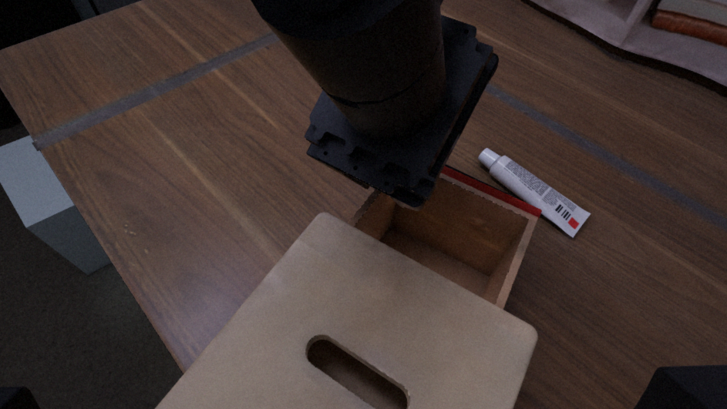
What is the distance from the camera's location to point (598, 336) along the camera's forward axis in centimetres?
32.8

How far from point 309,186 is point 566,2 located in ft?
1.601

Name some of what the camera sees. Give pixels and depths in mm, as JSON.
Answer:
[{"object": "white tube", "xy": [554, 209], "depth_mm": 386}]

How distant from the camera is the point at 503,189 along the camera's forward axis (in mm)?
414

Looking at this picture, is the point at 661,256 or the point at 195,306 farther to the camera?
the point at 661,256

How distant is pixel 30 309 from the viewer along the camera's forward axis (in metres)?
1.183

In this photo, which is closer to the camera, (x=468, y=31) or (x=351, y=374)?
(x=468, y=31)

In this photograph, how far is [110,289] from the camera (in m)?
1.229

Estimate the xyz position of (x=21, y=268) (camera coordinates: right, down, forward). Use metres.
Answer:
(-1.129, 0.211, 1.258)

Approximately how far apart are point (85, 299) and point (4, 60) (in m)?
0.941

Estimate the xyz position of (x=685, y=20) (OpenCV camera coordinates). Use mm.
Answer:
(403, -230, 490)

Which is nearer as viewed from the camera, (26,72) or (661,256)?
(661,256)

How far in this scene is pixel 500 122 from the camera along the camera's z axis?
0.473 m

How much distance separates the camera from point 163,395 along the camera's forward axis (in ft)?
3.484

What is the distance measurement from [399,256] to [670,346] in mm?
262

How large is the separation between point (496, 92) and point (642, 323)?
12.07 inches

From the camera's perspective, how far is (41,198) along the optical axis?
1.064 metres

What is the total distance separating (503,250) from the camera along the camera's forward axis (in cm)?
32.0
